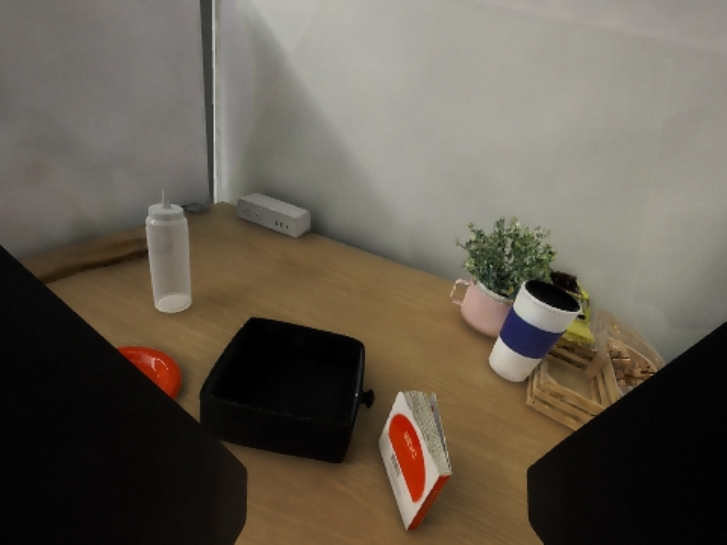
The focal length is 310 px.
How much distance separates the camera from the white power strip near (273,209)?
815 millimeters
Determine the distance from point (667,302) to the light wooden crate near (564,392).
493 millimeters
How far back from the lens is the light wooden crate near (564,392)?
454 millimeters
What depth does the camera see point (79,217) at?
610 millimeters
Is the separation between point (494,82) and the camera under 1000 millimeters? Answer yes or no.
yes
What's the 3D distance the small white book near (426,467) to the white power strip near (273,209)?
693 millimeters
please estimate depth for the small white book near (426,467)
282 millimeters
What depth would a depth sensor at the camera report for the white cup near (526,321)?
477 millimeters
